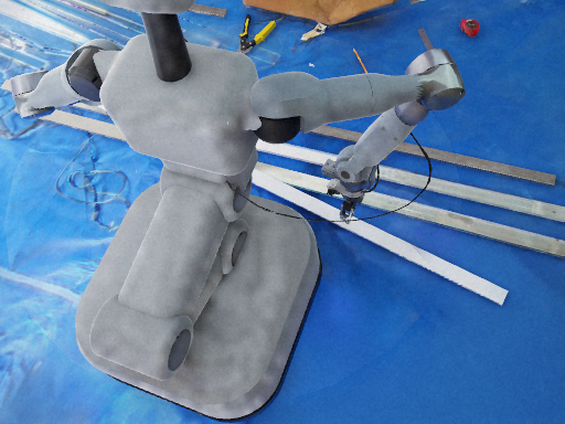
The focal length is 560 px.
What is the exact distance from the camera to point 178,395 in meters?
1.368

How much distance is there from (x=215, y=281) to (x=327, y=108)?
564 millimetres

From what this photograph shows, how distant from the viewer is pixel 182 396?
1365 mm

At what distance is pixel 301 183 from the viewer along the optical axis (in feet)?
6.114

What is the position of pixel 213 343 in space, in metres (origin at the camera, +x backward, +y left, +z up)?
(-1.390, 0.172, -0.329)

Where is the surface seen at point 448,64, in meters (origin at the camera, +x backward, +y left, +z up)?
(-1.133, -0.338, 0.300)

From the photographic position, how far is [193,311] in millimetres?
1337

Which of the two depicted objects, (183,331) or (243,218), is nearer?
(183,331)

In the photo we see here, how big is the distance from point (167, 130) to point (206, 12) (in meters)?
1.342

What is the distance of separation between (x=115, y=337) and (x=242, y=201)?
43.9cm

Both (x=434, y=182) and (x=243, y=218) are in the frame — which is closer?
(x=243, y=218)

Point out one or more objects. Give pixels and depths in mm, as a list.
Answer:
- long grey metal bar [444, 156]: 1849 mm
- pale metal bar [460, 191]: 1779 mm
- long metal strip [520, 236]: 1686 mm
- white metal strip [482, 286]: 1633 mm

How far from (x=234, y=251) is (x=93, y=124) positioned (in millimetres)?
969

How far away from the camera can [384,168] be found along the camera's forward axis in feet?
6.076

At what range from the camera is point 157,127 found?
112.8 cm

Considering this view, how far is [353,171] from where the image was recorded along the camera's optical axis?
1.422 m

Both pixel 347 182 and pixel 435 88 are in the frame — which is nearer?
pixel 435 88

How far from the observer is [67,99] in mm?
1315
